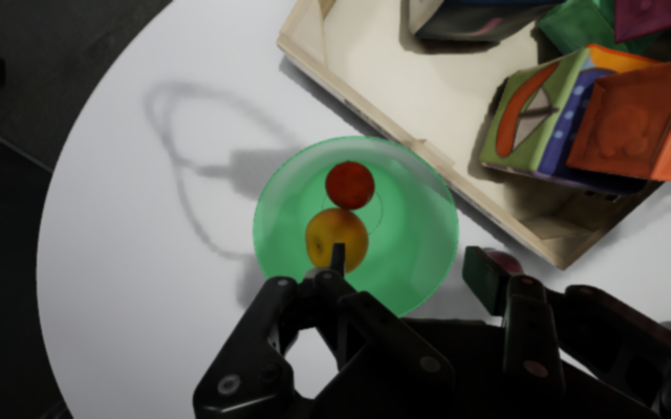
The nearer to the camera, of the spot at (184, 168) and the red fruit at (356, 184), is the red fruit at (356, 184).
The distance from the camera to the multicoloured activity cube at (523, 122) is 0.196 m.
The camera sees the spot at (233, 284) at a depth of 0.311 m.
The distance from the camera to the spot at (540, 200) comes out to 0.263 m.
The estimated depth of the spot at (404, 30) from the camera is 0.229 m.
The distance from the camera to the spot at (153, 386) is 0.359 m.
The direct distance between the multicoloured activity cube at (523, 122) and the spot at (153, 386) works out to 0.512 m.
